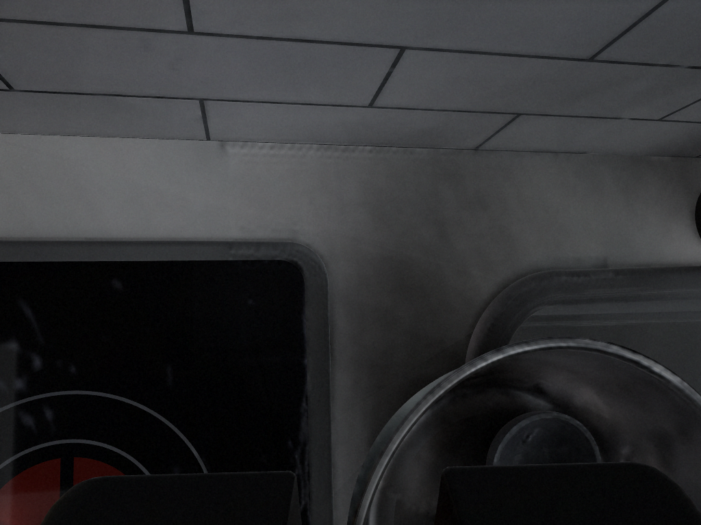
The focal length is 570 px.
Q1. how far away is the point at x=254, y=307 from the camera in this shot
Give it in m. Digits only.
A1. 0.192

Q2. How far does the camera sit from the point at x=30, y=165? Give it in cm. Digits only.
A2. 18.7

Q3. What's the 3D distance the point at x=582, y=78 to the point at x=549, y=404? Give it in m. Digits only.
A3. 0.107

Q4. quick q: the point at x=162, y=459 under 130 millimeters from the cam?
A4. no

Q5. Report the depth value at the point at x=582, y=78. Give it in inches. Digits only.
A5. 6.2

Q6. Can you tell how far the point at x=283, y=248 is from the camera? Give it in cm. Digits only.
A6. 19.6

